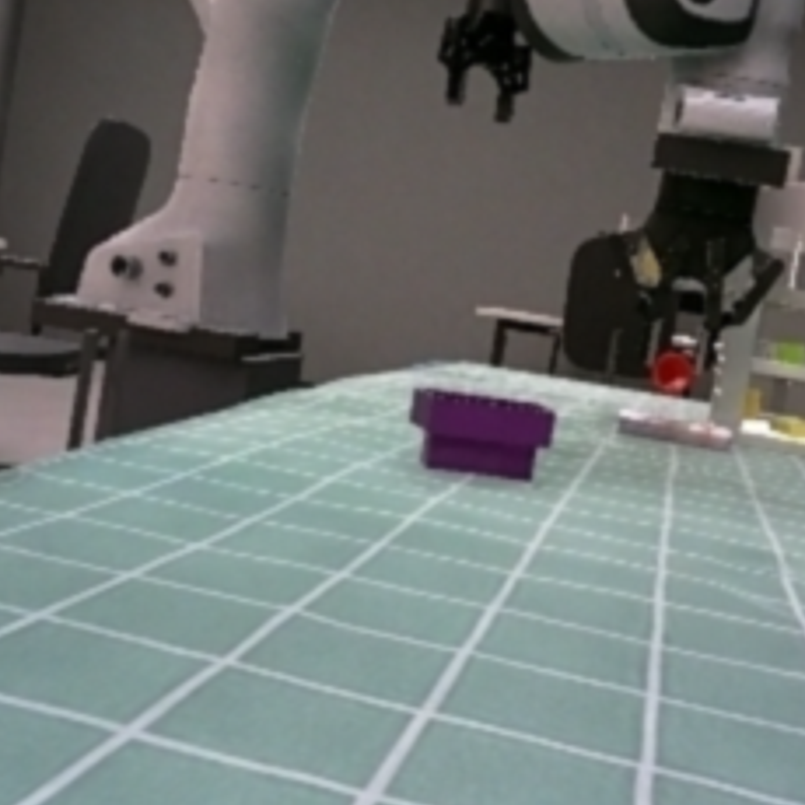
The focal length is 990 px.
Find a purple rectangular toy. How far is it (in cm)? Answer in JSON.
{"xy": [491, 425], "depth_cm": 47.4}
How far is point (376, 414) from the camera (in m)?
0.638
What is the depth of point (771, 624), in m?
0.308
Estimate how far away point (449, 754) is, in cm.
19.3
